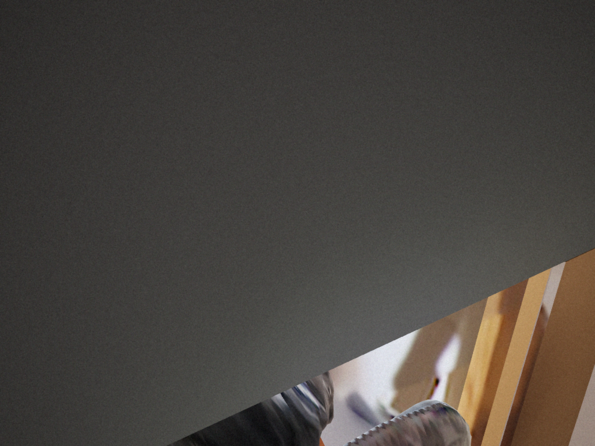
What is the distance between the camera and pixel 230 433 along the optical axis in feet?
4.208

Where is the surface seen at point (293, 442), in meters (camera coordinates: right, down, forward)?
(-0.003, 0.199, 1.317)

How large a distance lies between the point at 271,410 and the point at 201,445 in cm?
6.9

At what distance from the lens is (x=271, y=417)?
129.3 cm

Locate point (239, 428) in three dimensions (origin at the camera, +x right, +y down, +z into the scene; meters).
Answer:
(-0.051, 0.182, 1.284)

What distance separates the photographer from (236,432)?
1.283m

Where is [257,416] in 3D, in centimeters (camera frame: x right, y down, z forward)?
(-3.5, 17.1, 128.4)

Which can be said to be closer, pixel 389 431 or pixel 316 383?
pixel 389 431

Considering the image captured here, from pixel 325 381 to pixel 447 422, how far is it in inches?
5.75

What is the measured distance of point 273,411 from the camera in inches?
50.84

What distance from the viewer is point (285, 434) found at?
1.306m

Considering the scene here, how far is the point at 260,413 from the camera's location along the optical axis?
1286 mm

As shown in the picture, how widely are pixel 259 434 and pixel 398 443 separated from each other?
0.408 feet

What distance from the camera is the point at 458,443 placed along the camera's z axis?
4.420ft

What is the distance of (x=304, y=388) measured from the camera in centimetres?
132.9

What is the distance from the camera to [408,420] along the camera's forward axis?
126.9 centimetres

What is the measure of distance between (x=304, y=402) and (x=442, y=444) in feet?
0.431

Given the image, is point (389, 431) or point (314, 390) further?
point (314, 390)

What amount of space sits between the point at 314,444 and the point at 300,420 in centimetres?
4.3

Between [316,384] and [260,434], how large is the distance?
9.3cm
